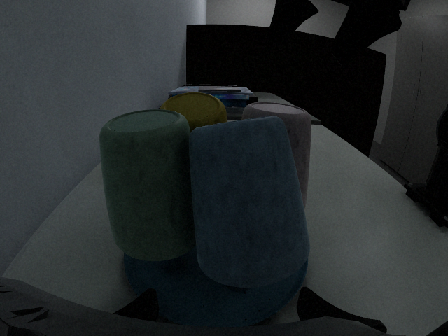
1. Is pixel (321, 178) on the gripper's right or left side?
A. left
B. right
B. right
2. Would the gripper have to move left or right to meet pixel (165, 295)?
A. right
B. left
B. left
3. How far ahead of your fingertips is pixel (165, 295), counting only the way the gripper faces?
A. 9.6 cm
B. 4.6 cm
C. 2.2 cm
D. 20.1 cm
C. 2.2 cm
4. Exercise: find the lateral displacement from the fingertips to pixel (342, 47).
A. 8.3 cm left
B. 8.3 cm right
B. 8.3 cm right
5. How far ahead of the fingertips, in the direction they point, is pixel (342, 47)?
0.8 cm
6. how far do I still have to push forward to be even with pixel (321, 178)
A. 22.3 cm
B. 8.0 cm
C. 13.4 cm
A. 22.3 cm
